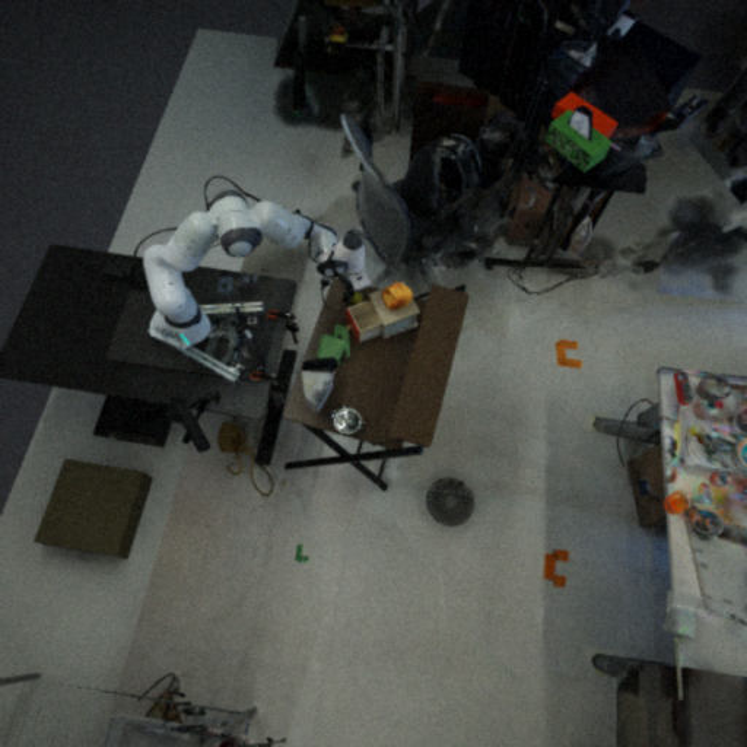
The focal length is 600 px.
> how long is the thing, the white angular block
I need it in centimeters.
approximately 19 centimetres
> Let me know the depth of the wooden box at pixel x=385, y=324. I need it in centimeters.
approximately 222 centimetres
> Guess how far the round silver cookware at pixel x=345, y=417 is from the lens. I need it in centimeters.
approximately 215 centimetres
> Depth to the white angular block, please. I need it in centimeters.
approximately 210 centimetres
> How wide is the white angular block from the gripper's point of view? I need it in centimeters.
approximately 10 centimetres
